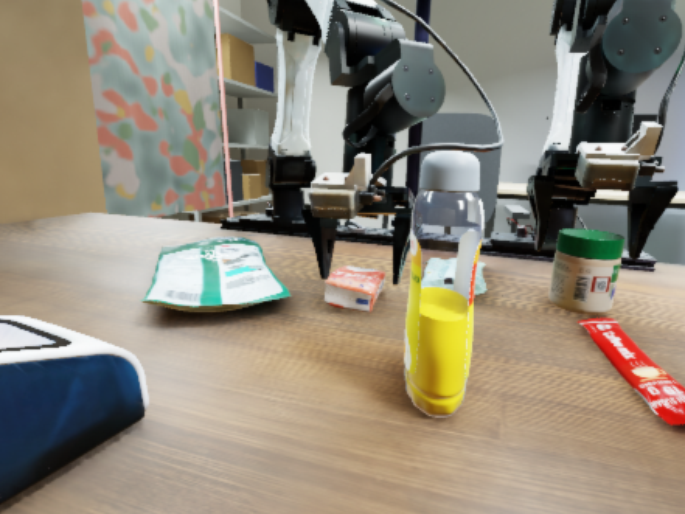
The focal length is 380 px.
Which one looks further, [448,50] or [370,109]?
[448,50]

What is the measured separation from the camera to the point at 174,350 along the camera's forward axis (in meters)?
0.330

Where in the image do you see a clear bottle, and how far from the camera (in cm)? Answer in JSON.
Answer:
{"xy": [446, 258], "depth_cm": 20.9}

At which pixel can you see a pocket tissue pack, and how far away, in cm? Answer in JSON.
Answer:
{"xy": [344, 286], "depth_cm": 39.5}

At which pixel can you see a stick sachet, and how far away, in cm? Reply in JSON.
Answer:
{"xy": [637, 376], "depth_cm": 25.7}

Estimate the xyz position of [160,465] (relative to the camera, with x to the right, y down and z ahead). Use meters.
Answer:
(-0.092, 0.109, 0.210)

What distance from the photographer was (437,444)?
0.700 feet

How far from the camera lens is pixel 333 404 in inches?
9.96

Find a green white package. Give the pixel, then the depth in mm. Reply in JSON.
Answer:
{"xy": [187, 272], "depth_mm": 498}

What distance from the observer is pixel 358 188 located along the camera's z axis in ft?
1.104

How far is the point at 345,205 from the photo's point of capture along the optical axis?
1.097ft

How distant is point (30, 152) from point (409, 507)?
1042mm

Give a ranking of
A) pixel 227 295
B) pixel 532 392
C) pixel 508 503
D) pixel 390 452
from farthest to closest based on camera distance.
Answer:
pixel 227 295 → pixel 532 392 → pixel 390 452 → pixel 508 503

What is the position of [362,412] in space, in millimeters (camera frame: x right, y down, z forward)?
(15, 100, 244)

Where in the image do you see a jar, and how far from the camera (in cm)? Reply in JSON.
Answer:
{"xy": [583, 277], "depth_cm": 37.3}

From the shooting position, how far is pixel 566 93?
21.42 inches

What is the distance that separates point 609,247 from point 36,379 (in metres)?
0.448

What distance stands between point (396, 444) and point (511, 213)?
1.473 m

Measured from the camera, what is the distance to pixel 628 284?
1.569 ft

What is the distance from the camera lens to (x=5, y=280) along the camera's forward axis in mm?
509

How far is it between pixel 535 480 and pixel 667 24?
354 millimetres

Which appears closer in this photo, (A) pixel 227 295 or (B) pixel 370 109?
(B) pixel 370 109
